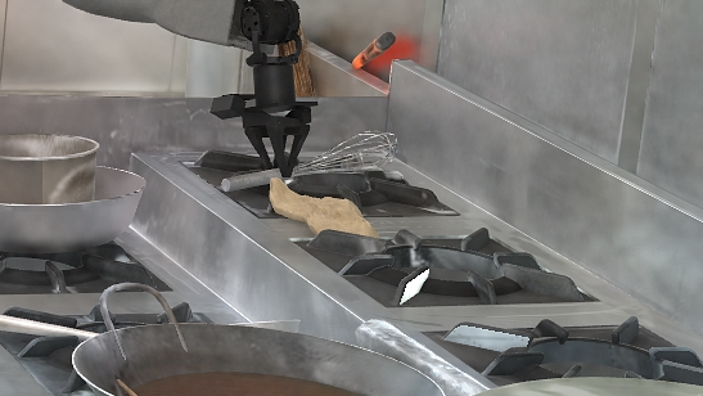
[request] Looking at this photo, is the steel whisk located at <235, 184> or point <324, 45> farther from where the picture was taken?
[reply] point <324, 45>
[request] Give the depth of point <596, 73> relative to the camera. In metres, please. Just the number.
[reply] 3.65
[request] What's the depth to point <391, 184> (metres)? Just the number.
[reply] 3.84
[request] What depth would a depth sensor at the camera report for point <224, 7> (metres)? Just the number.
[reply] 3.83
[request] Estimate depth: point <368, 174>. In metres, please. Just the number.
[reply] 3.91
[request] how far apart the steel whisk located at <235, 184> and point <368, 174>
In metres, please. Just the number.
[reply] 0.23
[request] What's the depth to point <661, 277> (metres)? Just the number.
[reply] 3.44
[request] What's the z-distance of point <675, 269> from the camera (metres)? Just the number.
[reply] 3.41
